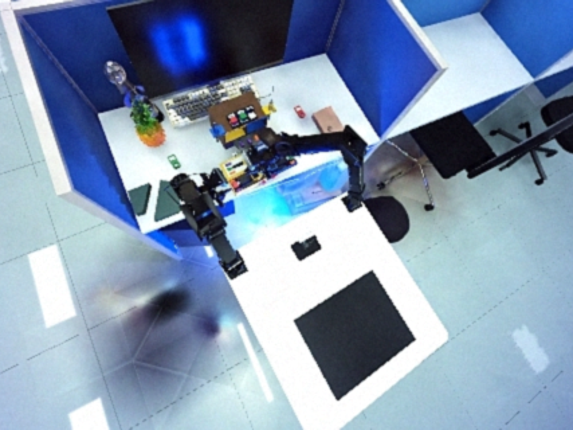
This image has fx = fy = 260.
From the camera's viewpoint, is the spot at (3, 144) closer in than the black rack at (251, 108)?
no
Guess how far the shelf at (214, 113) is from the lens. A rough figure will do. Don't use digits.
one hundred twelve centimetres
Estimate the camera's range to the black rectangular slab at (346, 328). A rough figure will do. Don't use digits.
one hundred four centimetres
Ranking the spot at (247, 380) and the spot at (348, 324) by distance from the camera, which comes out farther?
the spot at (247, 380)
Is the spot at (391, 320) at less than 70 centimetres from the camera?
no
